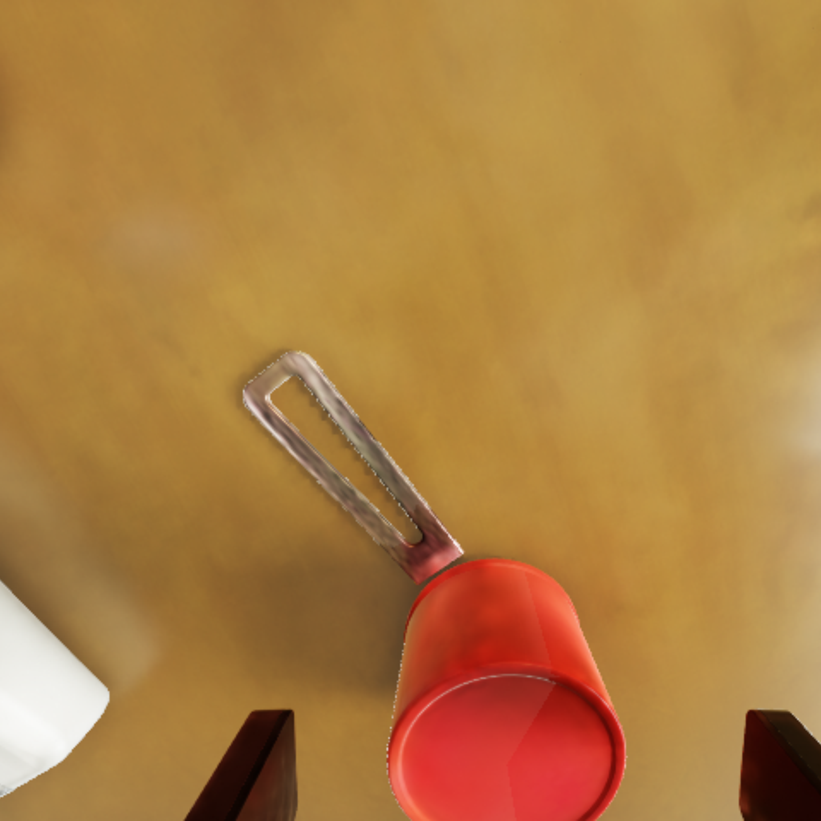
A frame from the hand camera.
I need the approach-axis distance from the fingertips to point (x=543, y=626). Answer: 7 millimeters
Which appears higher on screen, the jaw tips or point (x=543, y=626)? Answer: point (x=543, y=626)
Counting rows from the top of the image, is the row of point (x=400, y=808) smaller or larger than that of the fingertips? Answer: larger
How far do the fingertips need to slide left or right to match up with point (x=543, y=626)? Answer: 8 millimeters right
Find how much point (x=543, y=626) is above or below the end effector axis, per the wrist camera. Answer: 14 millimeters up
